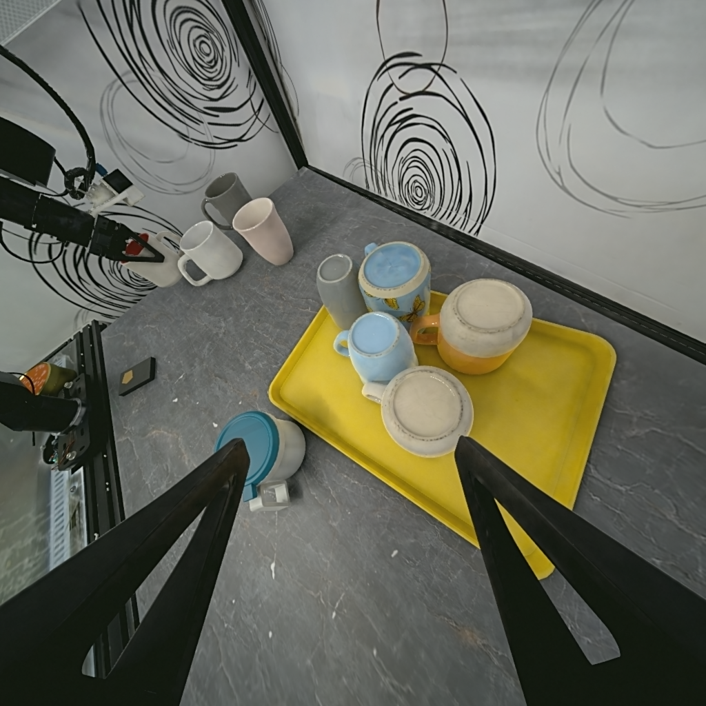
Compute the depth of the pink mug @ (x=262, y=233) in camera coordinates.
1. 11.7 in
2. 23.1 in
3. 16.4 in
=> 3
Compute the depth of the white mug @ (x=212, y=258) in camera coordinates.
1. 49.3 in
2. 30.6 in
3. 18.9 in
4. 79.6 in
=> 3
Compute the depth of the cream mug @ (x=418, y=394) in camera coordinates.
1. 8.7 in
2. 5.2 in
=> 1
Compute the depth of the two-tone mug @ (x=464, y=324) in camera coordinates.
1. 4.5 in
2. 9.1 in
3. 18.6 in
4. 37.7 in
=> 2
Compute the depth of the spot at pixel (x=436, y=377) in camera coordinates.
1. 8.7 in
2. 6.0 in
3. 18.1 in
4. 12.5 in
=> 1
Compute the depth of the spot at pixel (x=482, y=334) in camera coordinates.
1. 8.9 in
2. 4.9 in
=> 1
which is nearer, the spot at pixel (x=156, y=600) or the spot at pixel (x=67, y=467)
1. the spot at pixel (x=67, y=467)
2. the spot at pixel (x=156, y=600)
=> 2
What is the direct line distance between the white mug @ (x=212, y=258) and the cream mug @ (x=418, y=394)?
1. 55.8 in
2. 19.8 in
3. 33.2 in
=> 2
